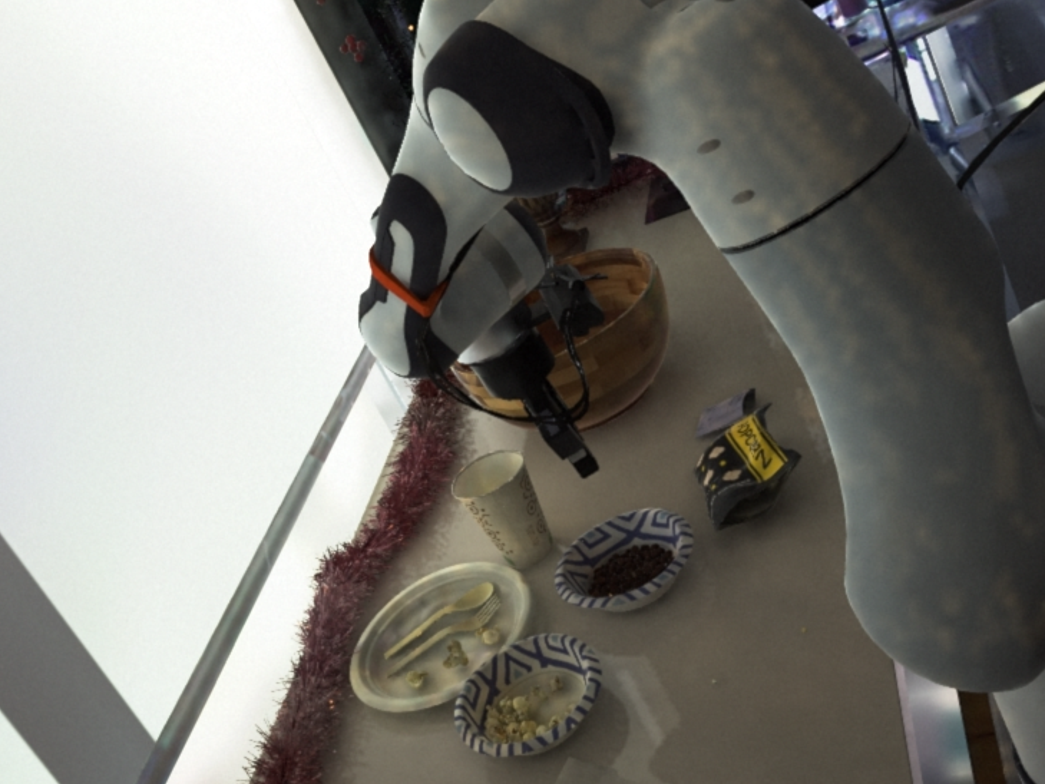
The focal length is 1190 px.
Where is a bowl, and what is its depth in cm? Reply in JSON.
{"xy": [598, 541], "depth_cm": 127.7}
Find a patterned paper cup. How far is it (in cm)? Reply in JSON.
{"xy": [498, 482], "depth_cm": 137.7}
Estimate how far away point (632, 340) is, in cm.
144.5
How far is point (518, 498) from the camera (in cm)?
130.6
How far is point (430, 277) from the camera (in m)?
0.901
